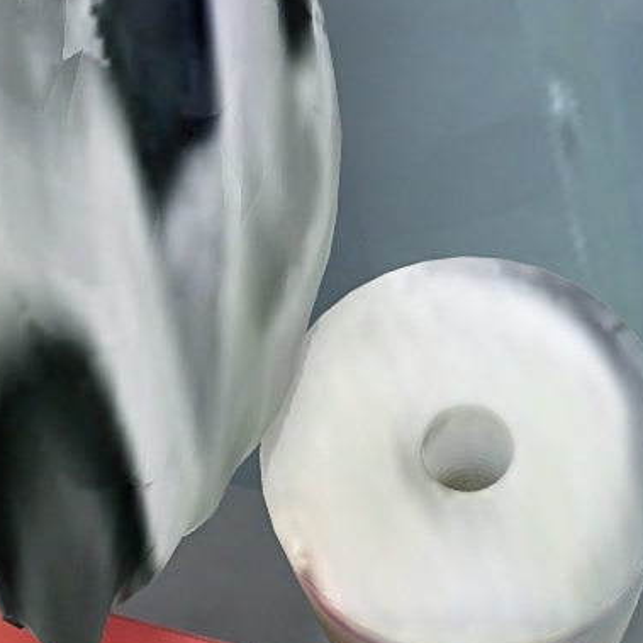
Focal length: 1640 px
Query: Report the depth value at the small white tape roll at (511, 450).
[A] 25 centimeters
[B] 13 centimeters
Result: A
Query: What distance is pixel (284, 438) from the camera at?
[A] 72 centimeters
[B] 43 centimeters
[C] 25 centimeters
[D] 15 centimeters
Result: C
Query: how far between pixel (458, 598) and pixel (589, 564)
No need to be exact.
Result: 2 centimeters.
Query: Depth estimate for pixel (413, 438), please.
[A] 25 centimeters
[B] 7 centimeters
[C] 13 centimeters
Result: A
